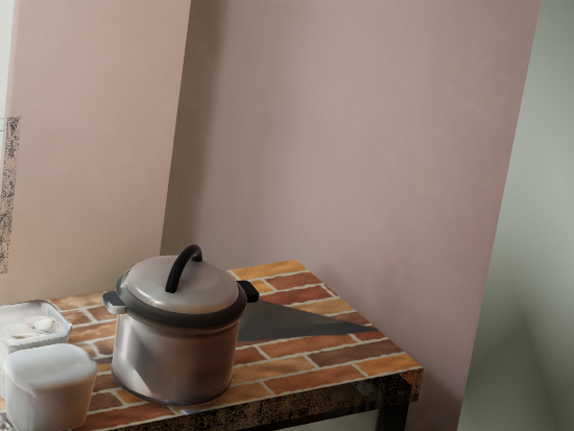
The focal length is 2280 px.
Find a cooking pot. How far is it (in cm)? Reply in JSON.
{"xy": [191, 349], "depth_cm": 443.2}
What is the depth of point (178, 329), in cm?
439.8
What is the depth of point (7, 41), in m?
5.029
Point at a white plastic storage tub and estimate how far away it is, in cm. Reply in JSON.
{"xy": [56, 402], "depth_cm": 431.4}
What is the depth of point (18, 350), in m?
4.385
